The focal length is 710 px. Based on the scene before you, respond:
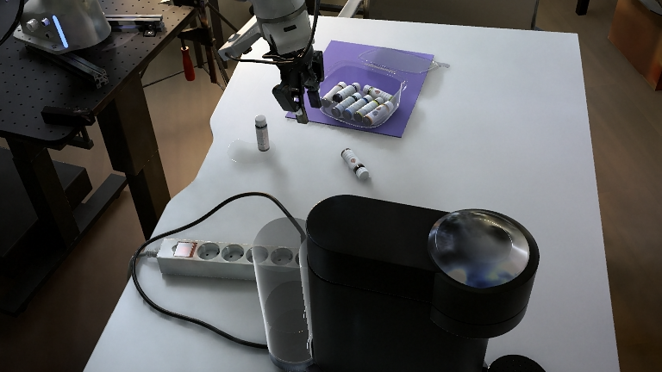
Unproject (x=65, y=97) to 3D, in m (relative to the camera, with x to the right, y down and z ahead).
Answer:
(-0.569, -0.190, 1.520)

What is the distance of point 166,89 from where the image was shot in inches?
114.96

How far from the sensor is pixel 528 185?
4.438 feet

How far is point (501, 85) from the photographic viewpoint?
159.6 centimetres

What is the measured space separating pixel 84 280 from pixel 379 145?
3.895 feet

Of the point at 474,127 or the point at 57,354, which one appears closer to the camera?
the point at 474,127

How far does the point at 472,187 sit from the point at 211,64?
0.869 m

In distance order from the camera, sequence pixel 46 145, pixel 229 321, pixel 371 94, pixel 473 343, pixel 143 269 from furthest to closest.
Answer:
pixel 371 94, pixel 46 145, pixel 143 269, pixel 229 321, pixel 473 343

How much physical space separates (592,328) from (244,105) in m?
0.858

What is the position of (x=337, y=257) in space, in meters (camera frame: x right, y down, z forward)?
(0.008, 0.086, 0.852)

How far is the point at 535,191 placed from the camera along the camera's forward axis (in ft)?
4.396

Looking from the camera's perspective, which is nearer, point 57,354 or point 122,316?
point 122,316

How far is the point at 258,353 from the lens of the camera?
1094 millimetres

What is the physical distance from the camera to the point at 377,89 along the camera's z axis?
1.552 meters

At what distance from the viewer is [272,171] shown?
4.605 feet

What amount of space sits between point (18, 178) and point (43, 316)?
490 mm

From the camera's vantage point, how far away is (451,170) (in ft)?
4.566

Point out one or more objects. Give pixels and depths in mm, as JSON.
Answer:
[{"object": "black power cable", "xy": [247, 344], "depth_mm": 1095}, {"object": "white power strip", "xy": [206, 262], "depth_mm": 1182}, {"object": "small bottle", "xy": [350, 158], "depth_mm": 1391}]
